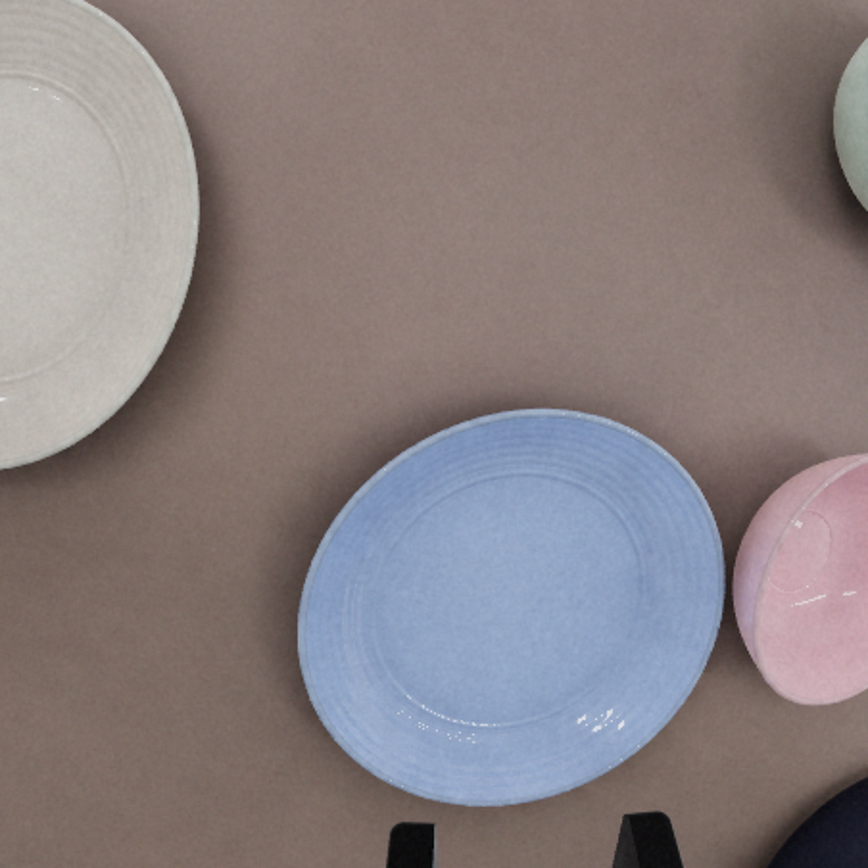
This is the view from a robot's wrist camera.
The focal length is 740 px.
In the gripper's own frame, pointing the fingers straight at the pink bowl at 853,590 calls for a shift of 8.3in to the right and 5.2in down.
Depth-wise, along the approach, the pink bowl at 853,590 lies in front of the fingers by 9.9in.
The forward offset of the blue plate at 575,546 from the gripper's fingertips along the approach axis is 9.1in.
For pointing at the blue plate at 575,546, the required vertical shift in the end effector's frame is down.
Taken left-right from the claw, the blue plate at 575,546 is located 1.6in to the right.
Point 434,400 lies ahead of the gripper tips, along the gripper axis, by 9.2in.
